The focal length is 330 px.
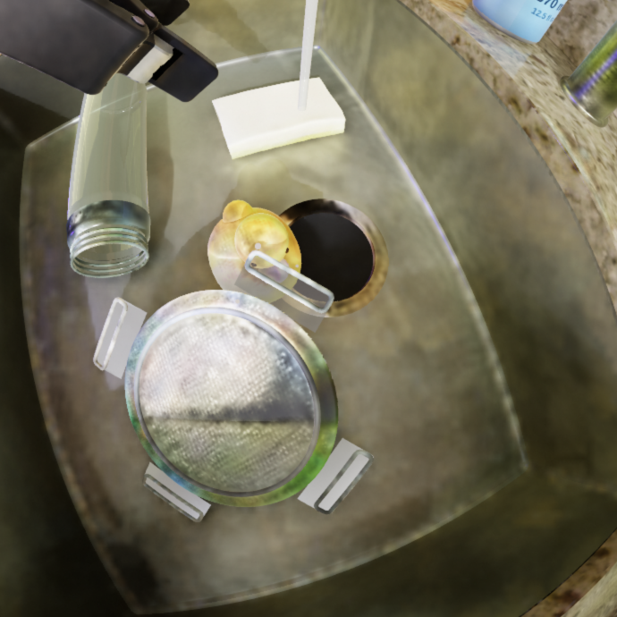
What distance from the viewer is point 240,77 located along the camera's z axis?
30.4 cm

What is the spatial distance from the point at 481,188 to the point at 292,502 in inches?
10.66

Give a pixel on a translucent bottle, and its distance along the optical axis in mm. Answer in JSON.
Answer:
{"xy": [102, 208], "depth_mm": 188}

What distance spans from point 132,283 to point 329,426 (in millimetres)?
193

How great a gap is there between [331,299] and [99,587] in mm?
297

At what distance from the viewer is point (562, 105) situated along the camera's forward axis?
137 millimetres

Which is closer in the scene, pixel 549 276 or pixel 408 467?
pixel 549 276

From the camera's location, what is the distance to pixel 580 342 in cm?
15.8

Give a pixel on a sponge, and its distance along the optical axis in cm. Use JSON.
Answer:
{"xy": [273, 122], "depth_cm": 26.6}

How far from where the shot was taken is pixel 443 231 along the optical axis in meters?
0.27

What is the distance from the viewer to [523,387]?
8.89 inches

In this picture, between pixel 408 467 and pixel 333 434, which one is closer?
pixel 333 434

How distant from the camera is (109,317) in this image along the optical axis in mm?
196

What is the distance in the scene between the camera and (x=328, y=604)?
165mm

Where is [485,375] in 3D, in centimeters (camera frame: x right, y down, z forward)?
(15.3, 5.7, 25.4)

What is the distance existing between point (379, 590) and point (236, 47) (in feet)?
1.72

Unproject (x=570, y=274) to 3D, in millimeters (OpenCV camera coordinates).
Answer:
(157, -21, 153)

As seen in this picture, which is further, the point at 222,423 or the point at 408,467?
the point at 408,467

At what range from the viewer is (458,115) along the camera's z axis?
0.19 meters
